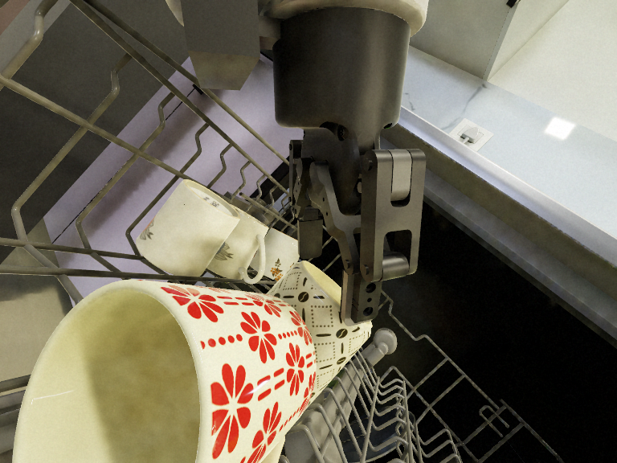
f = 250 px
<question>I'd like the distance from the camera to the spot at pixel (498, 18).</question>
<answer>Approx. 763 mm.</answer>
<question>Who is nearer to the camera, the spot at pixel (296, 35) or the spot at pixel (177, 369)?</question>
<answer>The spot at pixel (296, 35).</answer>
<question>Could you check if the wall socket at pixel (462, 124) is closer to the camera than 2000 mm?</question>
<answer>Yes.</answer>
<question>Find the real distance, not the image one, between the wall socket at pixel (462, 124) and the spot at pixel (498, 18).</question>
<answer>Approx. 301 mm.</answer>
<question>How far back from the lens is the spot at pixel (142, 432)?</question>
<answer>Approx. 114 mm.</answer>
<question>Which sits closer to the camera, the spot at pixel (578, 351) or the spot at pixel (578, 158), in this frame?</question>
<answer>The spot at pixel (578, 351).</answer>
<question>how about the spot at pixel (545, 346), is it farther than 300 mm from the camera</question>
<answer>Yes.</answer>
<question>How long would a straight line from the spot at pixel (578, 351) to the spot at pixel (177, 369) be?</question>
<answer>Approx. 583 mm.</answer>
